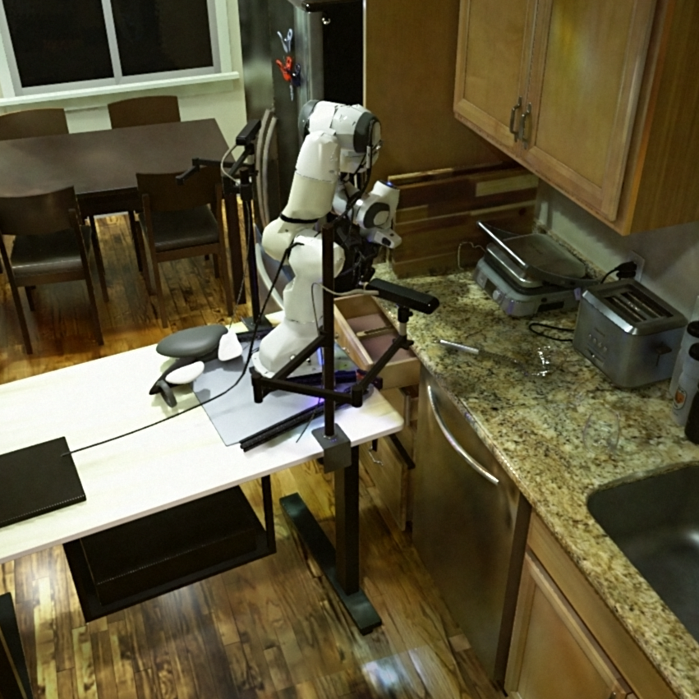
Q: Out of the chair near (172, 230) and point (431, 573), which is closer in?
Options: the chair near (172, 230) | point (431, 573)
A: point (431, 573)
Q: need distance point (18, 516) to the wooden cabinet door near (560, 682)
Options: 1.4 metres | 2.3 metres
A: 1.4 metres
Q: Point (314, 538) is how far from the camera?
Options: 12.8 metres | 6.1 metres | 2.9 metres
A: 2.9 metres
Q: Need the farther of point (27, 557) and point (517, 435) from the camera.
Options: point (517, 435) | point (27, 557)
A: point (27, 557)
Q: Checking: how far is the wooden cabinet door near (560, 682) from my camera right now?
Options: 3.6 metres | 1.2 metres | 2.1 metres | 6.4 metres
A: 2.1 metres
